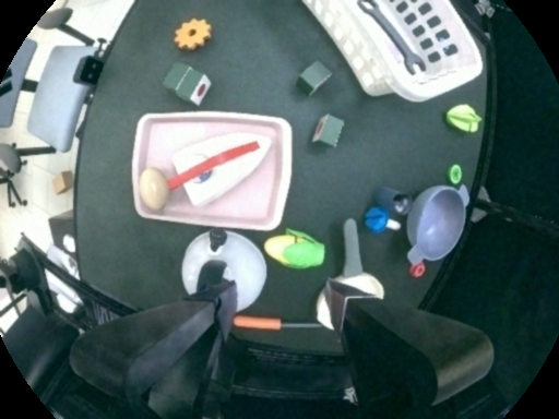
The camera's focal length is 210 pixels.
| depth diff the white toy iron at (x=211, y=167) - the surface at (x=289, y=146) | -6.7 cm |
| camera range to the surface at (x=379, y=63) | 15.4 cm |
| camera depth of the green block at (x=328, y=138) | 23.5 cm |
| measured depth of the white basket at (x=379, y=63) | 15.4 cm |
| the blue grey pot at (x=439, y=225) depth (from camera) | 30.7 cm |
